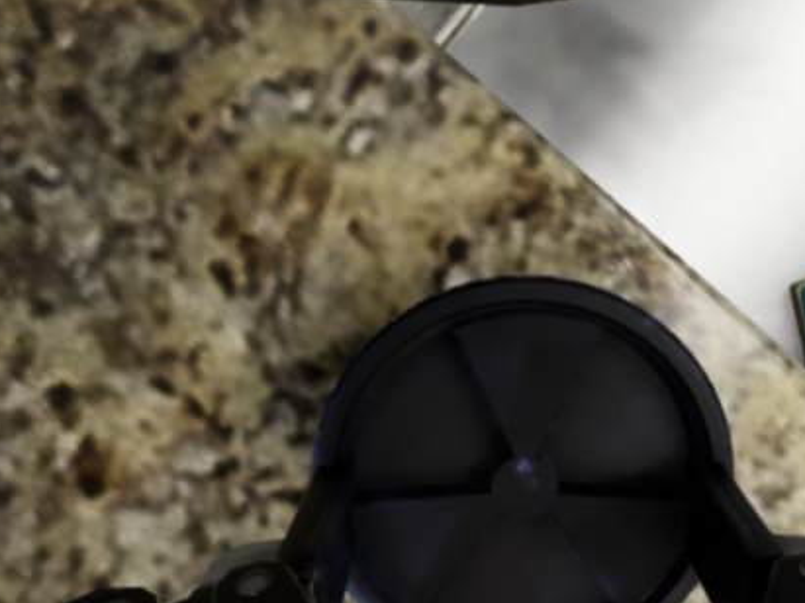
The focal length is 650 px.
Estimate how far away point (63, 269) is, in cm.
17.0
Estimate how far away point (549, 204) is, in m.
0.172
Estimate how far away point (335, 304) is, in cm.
17.4
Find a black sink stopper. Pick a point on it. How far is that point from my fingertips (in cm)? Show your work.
Where the fingertips would meet: pixel (528, 478), depth ~ 15.3 cm
Black sink stopper: pixel (520, 564), depth ~ 14.9 cm
Ahead = object depth - fingertip depth = 14.9 - 15.3 = -0.4 cm
Right of the fingertips ~ -0.2 cm
Down from the fingertips ~ 1.9 cm
Total distance = sqrt(ahead**2 + right**2 + down**2) = sqrt((-0.4)**2 + (-0.2)**2 + 1.9**2) = 2.0 cm
